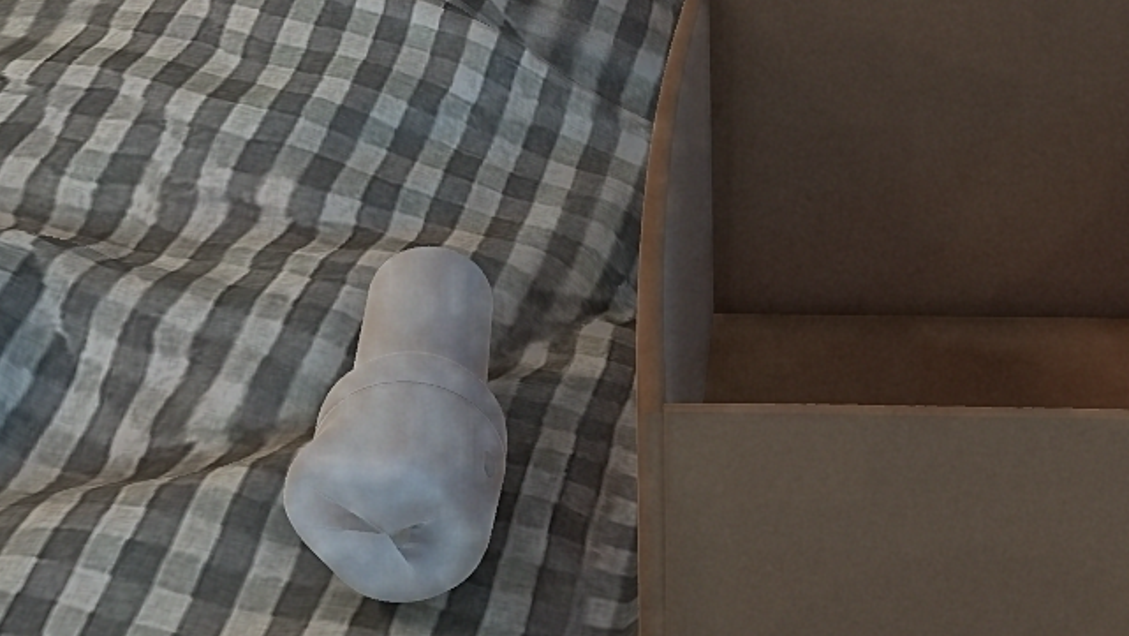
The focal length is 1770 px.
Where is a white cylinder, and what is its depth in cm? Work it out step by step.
Pixel: (404, 497)
Opposite edges: (331, 388), (505, 465)
Size in pixels = √((505 - 331)² + (465 - 388)²) = 190 px
Physical size ≈ 4.5 cm
Distance = focal length × physical size / size in pixels = 1770 × 4.5 / 190 = 41.9 cm
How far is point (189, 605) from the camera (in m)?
0.403
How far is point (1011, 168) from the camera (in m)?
0.499
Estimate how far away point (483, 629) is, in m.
0.402
